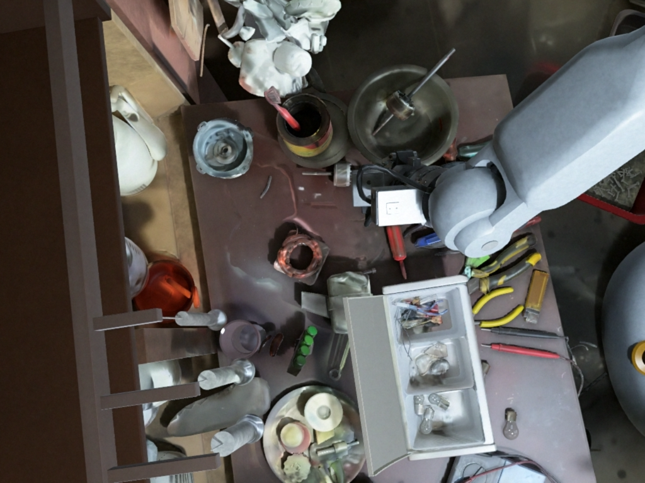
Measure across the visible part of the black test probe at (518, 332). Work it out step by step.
Physical size ≈ 12.3 cm
Endpoints: (482, 328), (558, 337)
Size in pixels = √((558 - 482)² + (337 - 328)²) = 77 px
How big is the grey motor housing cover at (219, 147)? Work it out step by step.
Physical size ≈ 10.2 cm
Endpoints: (192, 147), (253, 148)
Size in pixels = √((253 - 192)² + (148 - 147)²) = 61 px
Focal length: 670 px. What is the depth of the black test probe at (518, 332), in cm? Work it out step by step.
Depth = focal length × physical size / size in pixels = 670 × 12.3 / 77 = 107.0 cm
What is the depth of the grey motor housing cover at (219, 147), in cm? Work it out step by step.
Depth = focal length × physical size / size in pixels = 670 × 10.2 / 61 = 112.0 cm
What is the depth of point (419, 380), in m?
1.109
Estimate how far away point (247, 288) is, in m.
1.154
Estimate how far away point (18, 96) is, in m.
0.857
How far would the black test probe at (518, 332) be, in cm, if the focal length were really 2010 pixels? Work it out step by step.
Depth = focal length × physical size / size in pixels = 2010 × 12.3 / 77 = 321.1 cm
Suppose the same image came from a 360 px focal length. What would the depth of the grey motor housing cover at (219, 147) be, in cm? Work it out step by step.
Depth = focal length × physical size / size in pixels = 360 × 10.2 / 61 = 60.2 cm
